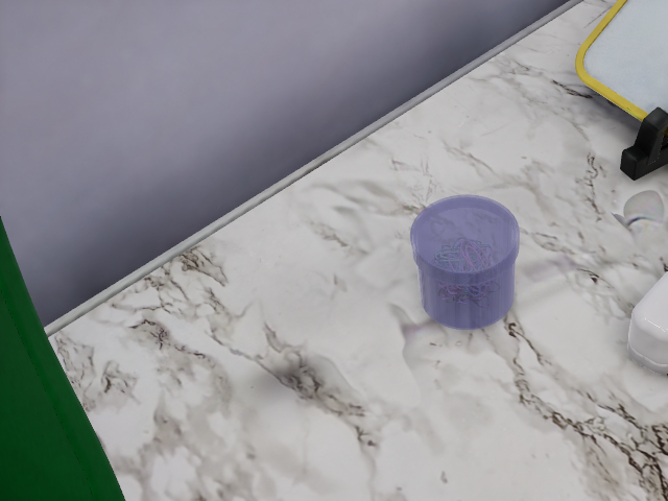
- How distant is the spot at pixel [405, 295] from the small purple round container at [457, 299]?
[1] 49mm
[2] 23mm
- [1] 49mm
- Tell me the distance from the viewpoint to the spot at pixel [394, 282].
[1] 273mm
[2] 567mm
- [2] 567mm
- Kindly provide the distance between the spot at pixel [394, 282] and the spot at pixel [353, 181].
[1] 441mm
[2] 89mm
[3] 258mm
[4] 151mm
- [2] 89mm
- Can you measure the spot at pixel [643, 410] to the spot at pixel [58, 123]?
[1] 351mm
[2] 196mm
- [1] 351mm
- How far off is the small purple round container at [457, 299] from whoever took this picture?
[1] 1026mm
[2] 517mm
- [2] 517mm
- How far back from the lens is the spot at pixel [58, 123]?
[1] 559mm
[2] 385mm
[3] 266mm
[4] 183mm
- [1] 559mm
- depth from camera for the spot at pixel [643, 410]
[1] 492mm
[2] 994mm
- [1] 492mm
